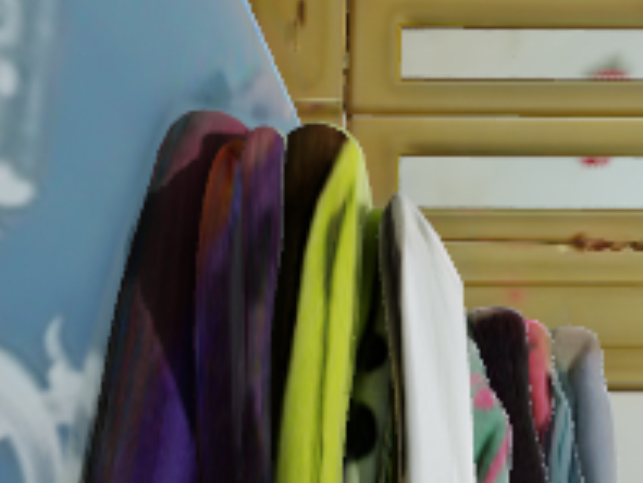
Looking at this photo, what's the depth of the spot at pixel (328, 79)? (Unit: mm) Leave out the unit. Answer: 1180
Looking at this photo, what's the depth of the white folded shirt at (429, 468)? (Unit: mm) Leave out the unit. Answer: 166
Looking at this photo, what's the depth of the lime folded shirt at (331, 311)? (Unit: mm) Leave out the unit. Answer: 178
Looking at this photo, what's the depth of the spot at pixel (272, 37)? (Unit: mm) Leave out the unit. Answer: 1248
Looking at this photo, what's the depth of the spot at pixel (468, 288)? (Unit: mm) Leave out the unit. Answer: 942
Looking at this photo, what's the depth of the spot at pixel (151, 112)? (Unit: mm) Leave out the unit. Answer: 229
